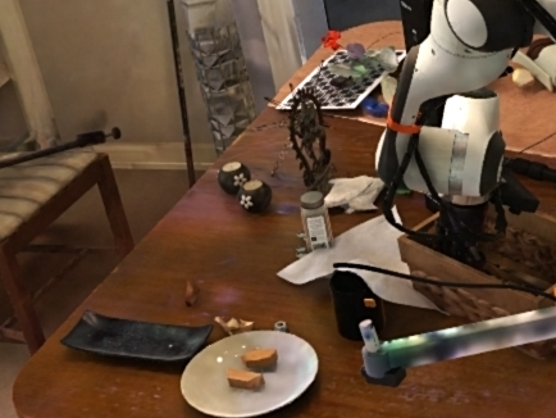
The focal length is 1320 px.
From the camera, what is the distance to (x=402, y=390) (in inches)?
79.01

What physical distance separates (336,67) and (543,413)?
47.16 inches

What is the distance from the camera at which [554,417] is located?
1896 millimetres

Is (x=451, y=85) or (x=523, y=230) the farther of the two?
(x=523, y=230)

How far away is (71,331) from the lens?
7.390ft

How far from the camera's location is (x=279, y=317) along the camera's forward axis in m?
2.23

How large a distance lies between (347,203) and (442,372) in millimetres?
545

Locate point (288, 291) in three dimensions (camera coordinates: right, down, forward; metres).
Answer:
(0.019, 0.144, 2.295)

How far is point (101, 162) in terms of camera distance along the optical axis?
3.65 meters

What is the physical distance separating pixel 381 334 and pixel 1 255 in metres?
1.49

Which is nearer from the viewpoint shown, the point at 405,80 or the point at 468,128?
the point at 405,80

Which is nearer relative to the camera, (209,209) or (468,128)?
(468,128)

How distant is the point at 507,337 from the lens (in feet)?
4.18

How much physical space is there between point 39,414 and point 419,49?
851mm

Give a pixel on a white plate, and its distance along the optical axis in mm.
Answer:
(301, 362), 2091 mm

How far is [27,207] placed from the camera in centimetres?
344.4

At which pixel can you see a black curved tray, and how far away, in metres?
(101, 330), 2.268 metres

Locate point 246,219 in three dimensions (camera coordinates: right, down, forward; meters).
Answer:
(-0.060, 0.021, 2.535)

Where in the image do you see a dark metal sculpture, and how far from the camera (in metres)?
[320,172], 2.550 metres

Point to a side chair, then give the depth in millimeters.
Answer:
(21, 199), 3476 millimeters

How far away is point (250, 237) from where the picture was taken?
2.47 metres
